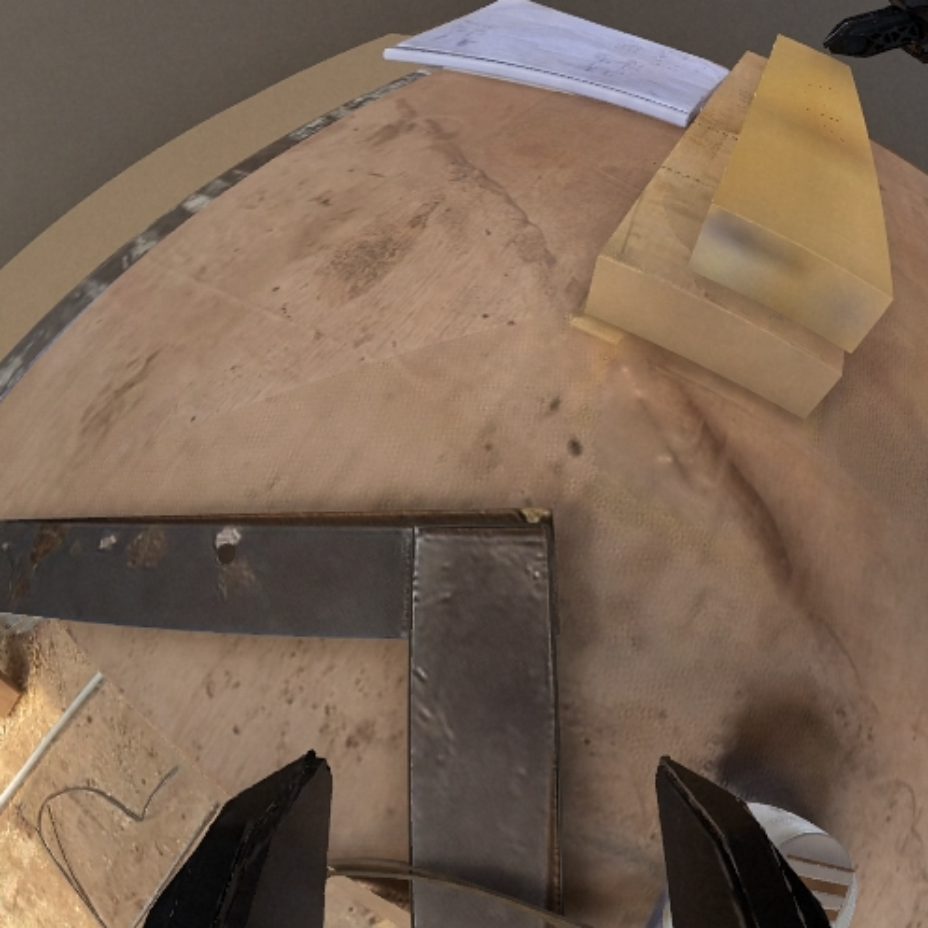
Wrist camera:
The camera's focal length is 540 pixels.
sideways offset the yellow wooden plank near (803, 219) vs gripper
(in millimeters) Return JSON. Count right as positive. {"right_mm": 106}
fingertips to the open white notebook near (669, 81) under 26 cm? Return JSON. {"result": false}
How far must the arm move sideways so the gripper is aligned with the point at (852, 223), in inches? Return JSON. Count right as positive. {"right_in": 5}
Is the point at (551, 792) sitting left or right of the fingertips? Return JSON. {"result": "right"}
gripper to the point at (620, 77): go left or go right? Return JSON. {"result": "right"}
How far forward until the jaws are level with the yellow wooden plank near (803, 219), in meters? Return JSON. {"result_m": 0.10}
